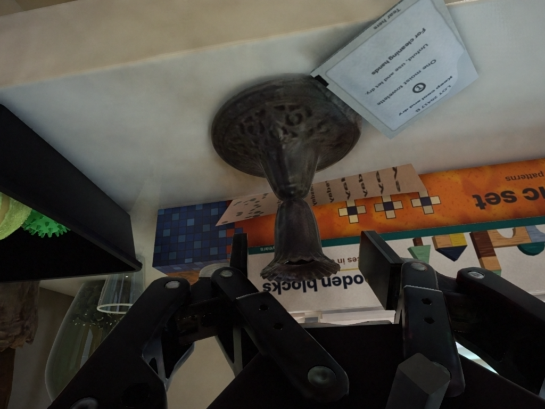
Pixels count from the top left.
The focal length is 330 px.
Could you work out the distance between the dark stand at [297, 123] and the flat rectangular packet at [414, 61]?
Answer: 6.4 cm
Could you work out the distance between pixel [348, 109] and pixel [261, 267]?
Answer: 12.7 cm
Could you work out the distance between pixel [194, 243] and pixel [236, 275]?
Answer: 16.3 cm
